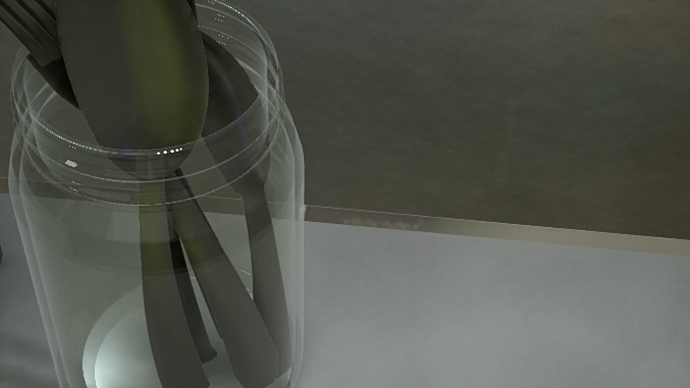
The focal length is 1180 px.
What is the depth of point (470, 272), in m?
0.445
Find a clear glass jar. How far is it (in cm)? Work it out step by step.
Location: (125, 237)
Edge pixels: (28, 266), (303, 195)
Size in the image = sqrt((303 - 28)**2 + (266 - 195)**2) = 284 px
Actual size ~ 7.9 cm
Depth = focal length * actual size / size in the image = 1180 * 7.9 / 284 = 32.8 cm
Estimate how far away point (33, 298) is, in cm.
42.5
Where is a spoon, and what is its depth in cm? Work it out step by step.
Location: (155, 79)
Edge pixels: (63, 53), (195, 20)
Size in the image = sqrt((195 - 63)**2 + (53 - 20)**2) = 136 px
Actual size ~ 3.6 cm
Depth = focal length * actual size / size in the image = 1180 * 3.6 / 136 = 31.2 cm
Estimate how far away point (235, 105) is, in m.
0.343
